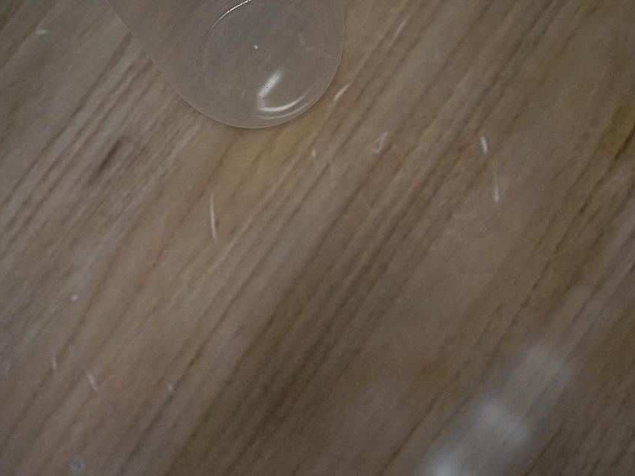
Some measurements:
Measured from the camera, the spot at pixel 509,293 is 21.6 cm away.
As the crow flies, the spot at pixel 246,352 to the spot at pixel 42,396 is 7.3 cm.
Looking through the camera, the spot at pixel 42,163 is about 24.7 cm away.
